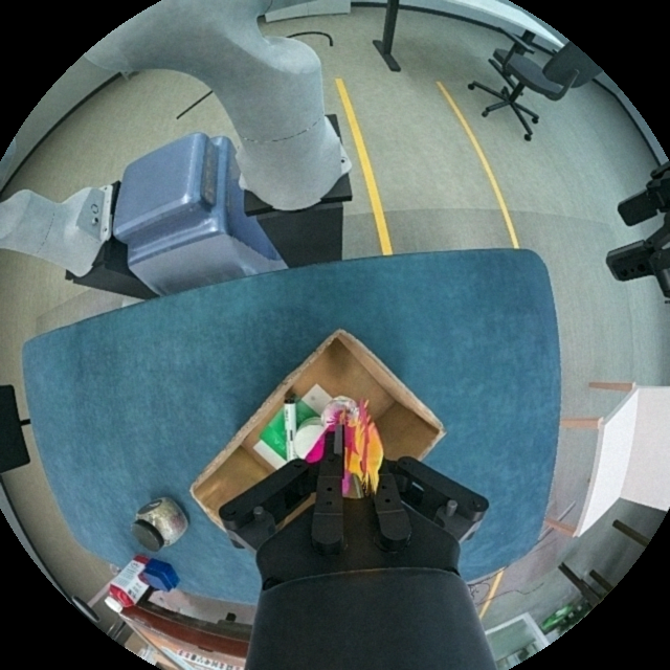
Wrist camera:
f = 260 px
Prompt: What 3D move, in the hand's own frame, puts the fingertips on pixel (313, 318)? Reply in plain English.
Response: That's 4.1 centimetres to the left, 5.8 centimetres up and 20.7 centimetres forward.

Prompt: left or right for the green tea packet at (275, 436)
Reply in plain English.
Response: Left for the green tea packet at (275, 436).

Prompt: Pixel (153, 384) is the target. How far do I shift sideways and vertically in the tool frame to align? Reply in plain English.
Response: Aligning the claw with pixel (153, 384) in gripper coordinates takes 32.4 centimetres to the left and 4.9 centimetres down.

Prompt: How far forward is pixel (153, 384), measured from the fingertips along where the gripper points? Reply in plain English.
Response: 18.7 centimetres or so.

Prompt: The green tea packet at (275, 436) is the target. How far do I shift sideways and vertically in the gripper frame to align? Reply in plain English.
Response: The alignment correction needed for the green tea packet at (275, 436) in gripper coordinates is 9.5 centimetres to the left and 10.2 centimetres down.

